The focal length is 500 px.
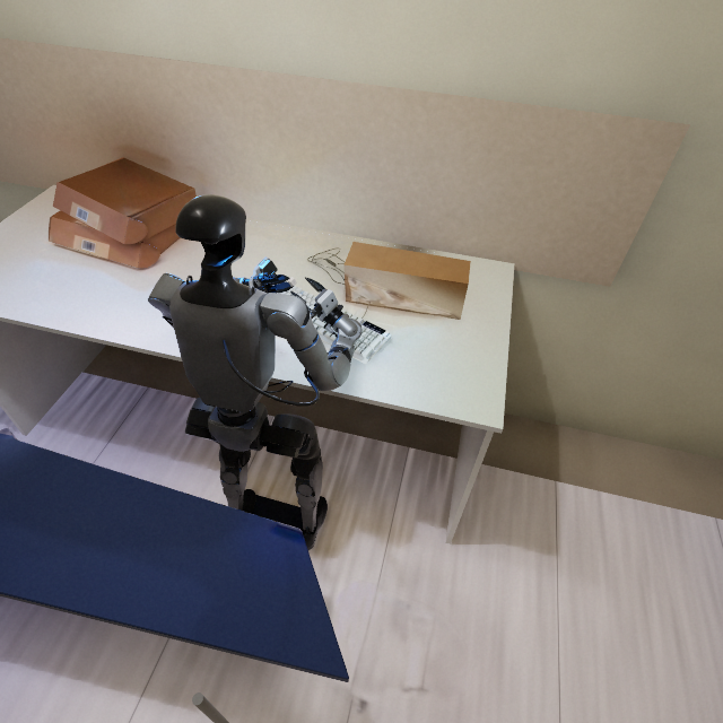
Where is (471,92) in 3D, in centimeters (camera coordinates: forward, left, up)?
(138.4, -30.4, 74.4)

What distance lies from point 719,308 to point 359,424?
1385 millimetres

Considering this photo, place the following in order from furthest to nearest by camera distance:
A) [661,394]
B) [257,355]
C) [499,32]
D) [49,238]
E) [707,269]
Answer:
[661,394] → [49,238] → [707,269] → [499,32] → [257,355]

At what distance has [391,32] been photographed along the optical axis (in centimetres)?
133.0

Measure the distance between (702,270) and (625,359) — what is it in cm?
43.0

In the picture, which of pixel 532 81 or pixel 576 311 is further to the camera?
pixel 576 311

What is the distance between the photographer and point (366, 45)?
4.486 ft

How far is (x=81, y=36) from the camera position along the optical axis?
1.54 metres

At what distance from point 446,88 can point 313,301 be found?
27.62 inches

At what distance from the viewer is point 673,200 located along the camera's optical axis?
4.765 ft

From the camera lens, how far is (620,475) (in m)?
2.07

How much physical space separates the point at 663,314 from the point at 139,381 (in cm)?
217.2

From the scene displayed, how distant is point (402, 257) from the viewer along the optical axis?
1466mm

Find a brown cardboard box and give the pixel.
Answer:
(129, 214)

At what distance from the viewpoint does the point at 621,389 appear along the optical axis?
2003mm

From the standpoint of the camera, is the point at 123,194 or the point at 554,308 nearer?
the point at 123,194

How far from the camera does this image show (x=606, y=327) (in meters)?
1.81

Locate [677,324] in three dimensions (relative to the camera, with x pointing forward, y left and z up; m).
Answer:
(1.736, -1.094, 0.127)
